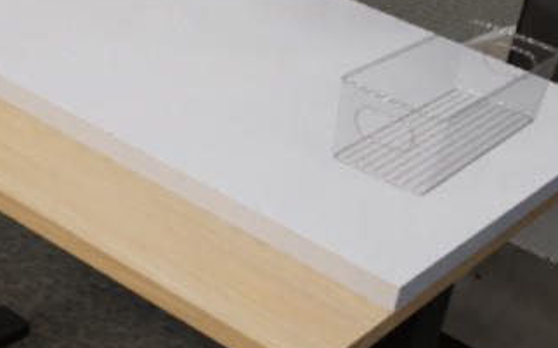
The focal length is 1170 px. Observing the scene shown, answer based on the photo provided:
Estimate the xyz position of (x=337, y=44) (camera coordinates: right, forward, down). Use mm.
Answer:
(61, 1222, -135)

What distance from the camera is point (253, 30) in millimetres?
1214

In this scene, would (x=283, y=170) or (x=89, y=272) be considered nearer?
(x=283, y=170)

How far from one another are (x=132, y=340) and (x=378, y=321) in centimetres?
91.1

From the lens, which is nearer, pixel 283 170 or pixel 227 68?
pixel 283 170

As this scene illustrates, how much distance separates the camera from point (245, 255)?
33.81 inches

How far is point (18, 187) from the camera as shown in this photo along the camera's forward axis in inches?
34.93

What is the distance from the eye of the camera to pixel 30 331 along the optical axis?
1.646 metres

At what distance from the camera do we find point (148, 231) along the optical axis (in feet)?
2.837

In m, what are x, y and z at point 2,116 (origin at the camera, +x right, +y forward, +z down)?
(-0.232, 0.987, -0.048)

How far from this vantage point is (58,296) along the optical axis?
173.2 centimetres

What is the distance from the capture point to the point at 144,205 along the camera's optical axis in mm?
898

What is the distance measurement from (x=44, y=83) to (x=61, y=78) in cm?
2.1

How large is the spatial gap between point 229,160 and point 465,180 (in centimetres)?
20.2

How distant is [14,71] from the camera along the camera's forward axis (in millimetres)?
1018

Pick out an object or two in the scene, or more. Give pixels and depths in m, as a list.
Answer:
- clear plastic bin (421, 139): 0.919 m

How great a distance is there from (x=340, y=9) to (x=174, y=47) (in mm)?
263

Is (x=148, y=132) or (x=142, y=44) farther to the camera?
(x=142, y=44)
